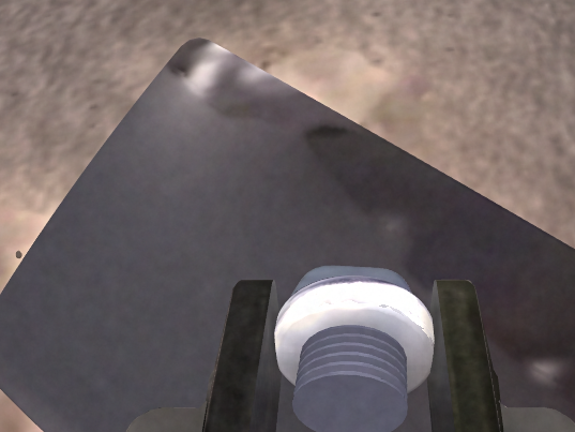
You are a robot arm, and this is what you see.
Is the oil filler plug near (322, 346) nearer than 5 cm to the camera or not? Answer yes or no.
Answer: No
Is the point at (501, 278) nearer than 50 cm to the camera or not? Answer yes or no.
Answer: Yes
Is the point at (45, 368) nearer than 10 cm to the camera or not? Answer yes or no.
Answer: No
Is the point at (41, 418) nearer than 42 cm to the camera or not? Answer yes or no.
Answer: Yes
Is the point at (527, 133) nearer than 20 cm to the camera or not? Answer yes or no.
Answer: No
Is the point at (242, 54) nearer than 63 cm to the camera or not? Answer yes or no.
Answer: Yes
